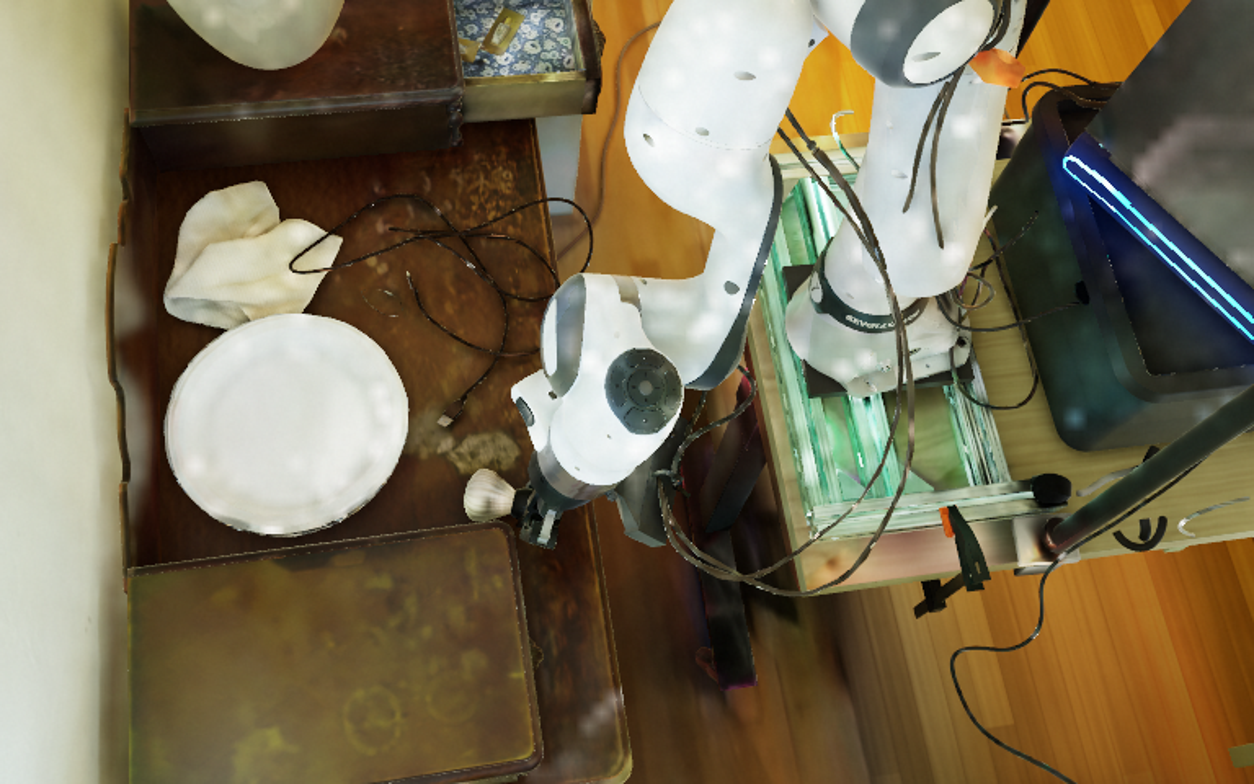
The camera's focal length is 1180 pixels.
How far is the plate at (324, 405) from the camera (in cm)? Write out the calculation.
True size: about 25.7 cm
Edges: (195, 501), (380, 347)
Size in the image = sqrt((380 - 195)^2 + (501 - 347)^2) = 241 px
Distance from the camera = focal length * true size / size in the image = 1180 * 25.7 / 241 = 125.8 cm
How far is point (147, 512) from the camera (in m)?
1.228
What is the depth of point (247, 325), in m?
1.332
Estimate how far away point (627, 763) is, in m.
1.222
